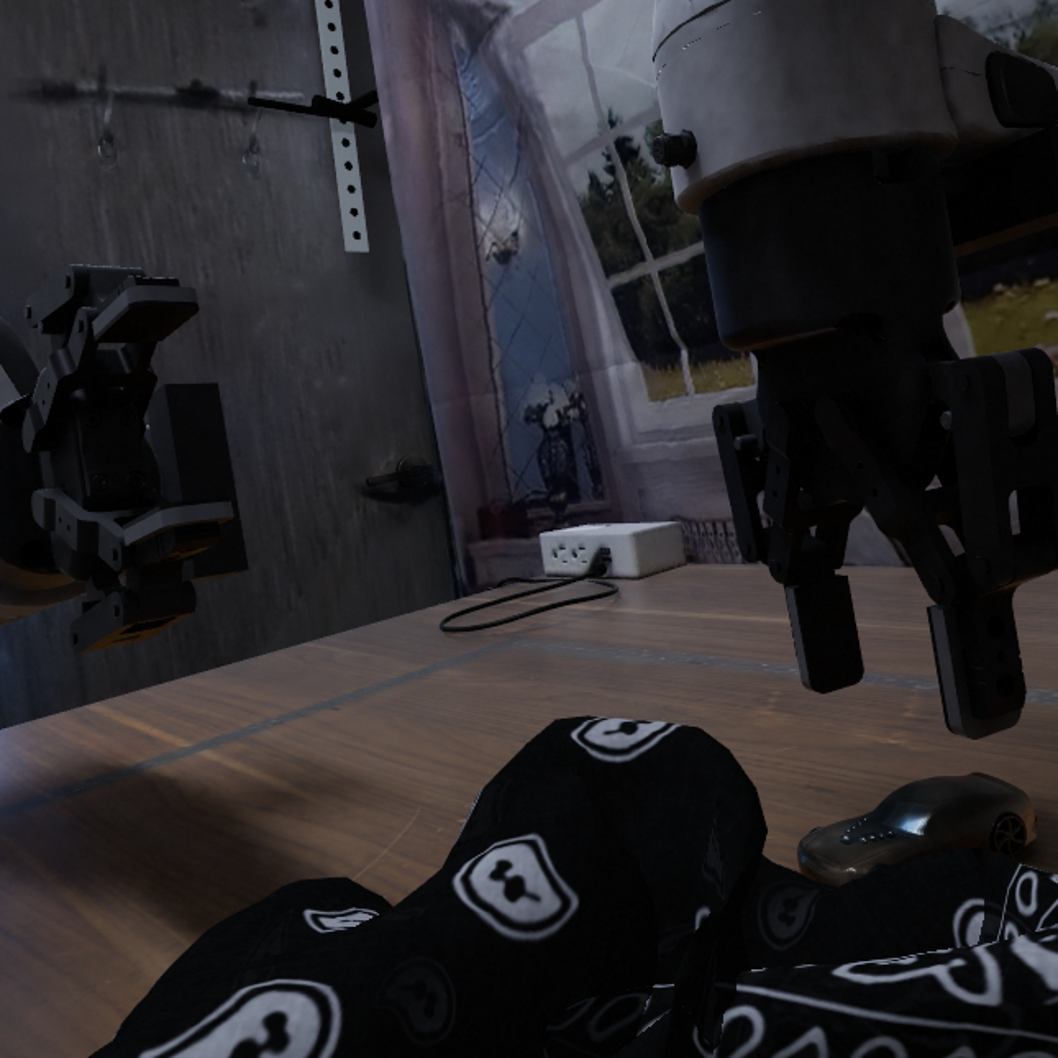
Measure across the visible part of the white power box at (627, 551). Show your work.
Real size ≈ 15.5 cm
Edges: (541, 554), (685, 550)
Size in pixels = √((685 - 541)² + (554 - 550)²) = 144 px
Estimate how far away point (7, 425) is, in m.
0.399
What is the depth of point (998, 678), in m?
0.268
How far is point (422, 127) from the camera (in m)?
1.179
